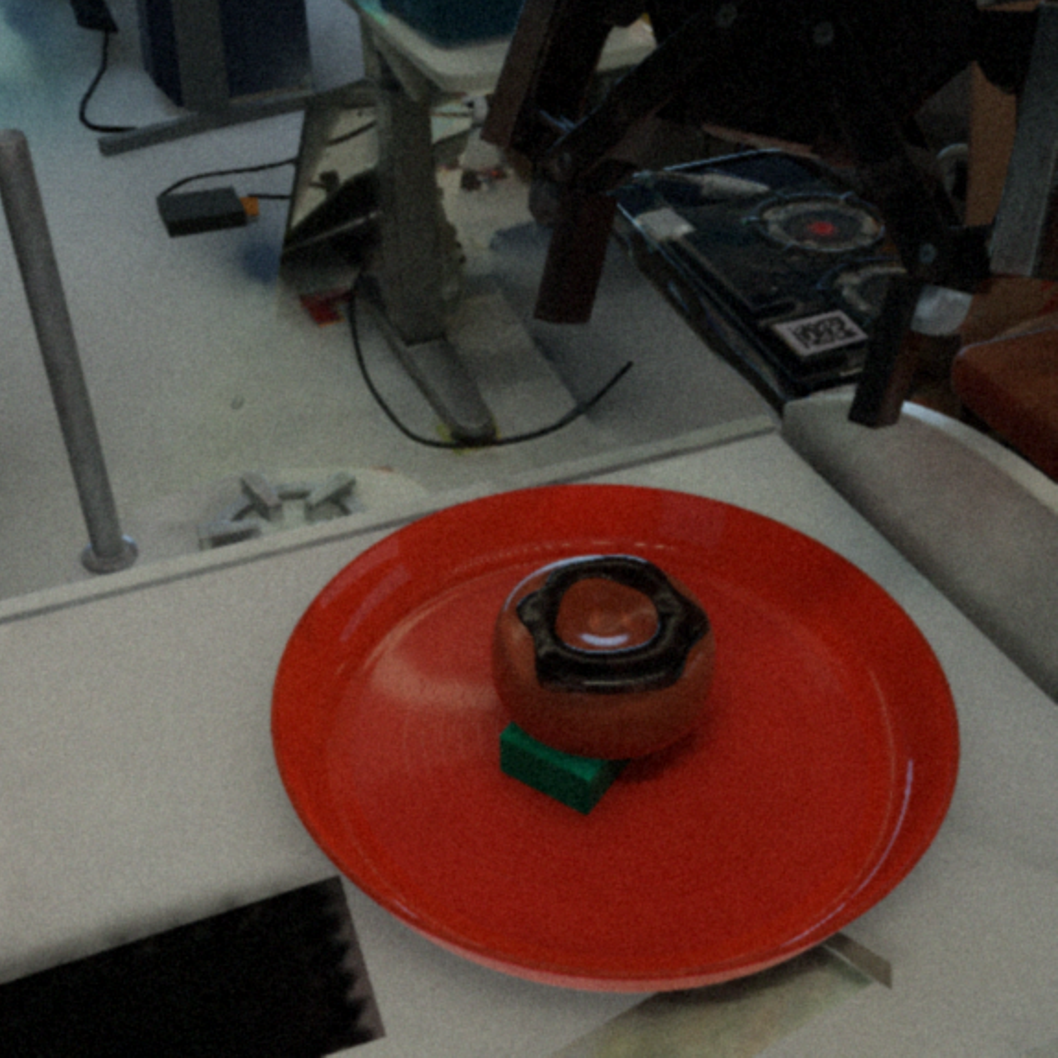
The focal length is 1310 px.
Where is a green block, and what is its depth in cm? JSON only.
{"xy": [546, 765], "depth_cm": 34.1}
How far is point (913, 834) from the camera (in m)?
0.324
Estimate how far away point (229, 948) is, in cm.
31.9
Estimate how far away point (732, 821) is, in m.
0.341
